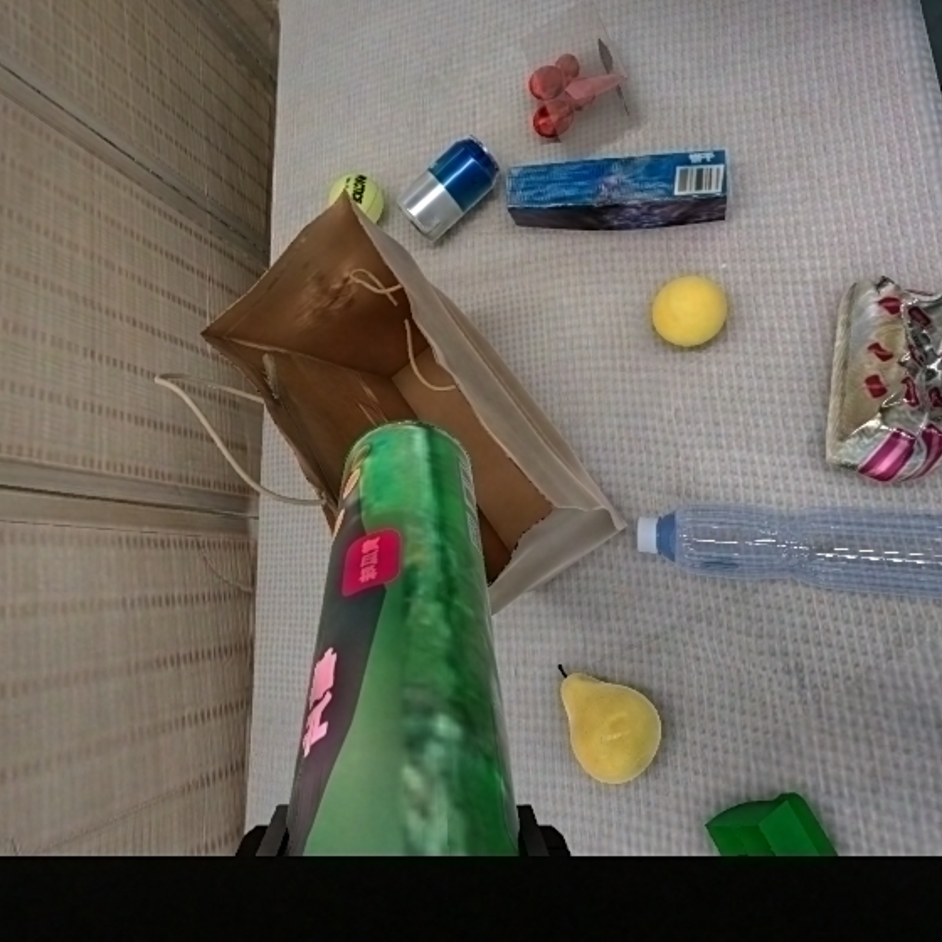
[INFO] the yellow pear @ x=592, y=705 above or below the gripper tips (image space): above
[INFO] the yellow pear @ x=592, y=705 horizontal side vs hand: right
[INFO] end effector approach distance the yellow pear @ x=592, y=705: 14.1 in
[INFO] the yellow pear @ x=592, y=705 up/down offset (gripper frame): 3.4 in down
